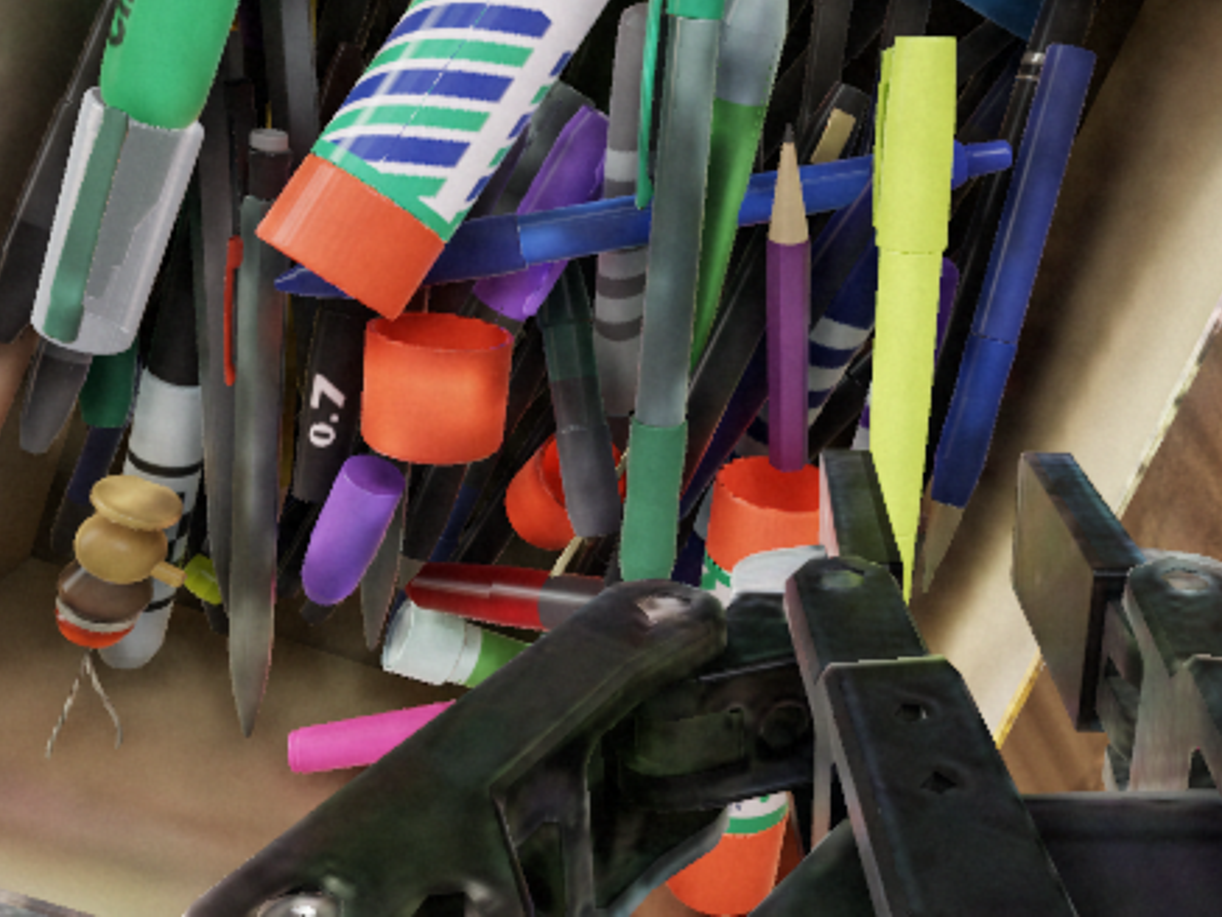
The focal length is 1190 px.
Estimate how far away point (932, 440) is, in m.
0.244
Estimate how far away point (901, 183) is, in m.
0.203
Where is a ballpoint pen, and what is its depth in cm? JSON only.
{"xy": [655, 482], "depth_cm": 22.3}
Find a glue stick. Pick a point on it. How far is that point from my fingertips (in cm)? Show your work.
Where the fingertips would meet: at (939, 518), depth ≈ 17.1 cm
Glue stick: at (468, 51), depth ≈ 19.2 cm
Forward = object depth - fingertip depth = 19.2 - 17.1 = 2.1 cm
Right of the fingertips ≈ -7.2 cm
Down from the fingertips ≈ -7.3 cm
Distance = √(forward² + right² + down²) = √(2.1² + (-7.2)² + (-7.3)²) = 10.5 cm
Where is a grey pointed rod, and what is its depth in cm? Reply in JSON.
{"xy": [258, 504], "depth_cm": 23.7}
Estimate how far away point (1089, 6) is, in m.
0.231
